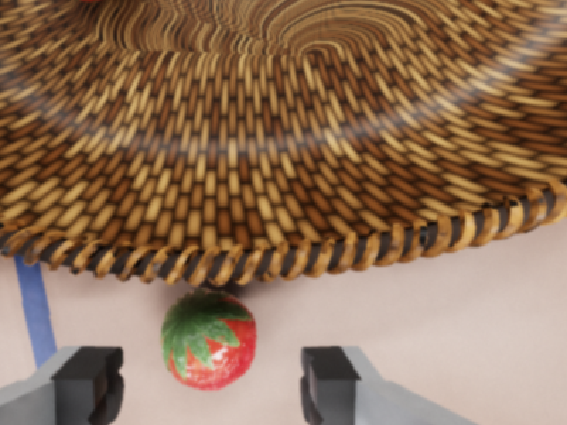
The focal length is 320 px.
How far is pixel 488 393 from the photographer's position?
14.2 cm

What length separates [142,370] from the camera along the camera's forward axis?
0.119 metres

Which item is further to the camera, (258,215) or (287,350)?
(287,350)

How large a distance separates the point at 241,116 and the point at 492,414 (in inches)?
6.07

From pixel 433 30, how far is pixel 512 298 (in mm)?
107

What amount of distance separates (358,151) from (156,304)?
0.310 ft

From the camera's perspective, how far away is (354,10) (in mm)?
116

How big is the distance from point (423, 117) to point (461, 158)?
2.2 centimetres

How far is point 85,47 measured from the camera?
4.00 inches

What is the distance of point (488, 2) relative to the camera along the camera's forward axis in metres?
0.124

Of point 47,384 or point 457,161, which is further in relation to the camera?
point 457,161

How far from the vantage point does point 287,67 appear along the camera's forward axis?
114mm

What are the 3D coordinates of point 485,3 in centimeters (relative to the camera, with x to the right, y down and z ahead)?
(7.0, -7.6, 12.4)

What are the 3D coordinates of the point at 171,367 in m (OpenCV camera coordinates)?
(-0.035, 0.047, 0.093)

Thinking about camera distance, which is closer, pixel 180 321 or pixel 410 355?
pixel 180 321

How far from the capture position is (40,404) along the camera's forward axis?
0.058m

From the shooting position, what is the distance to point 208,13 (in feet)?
0.352
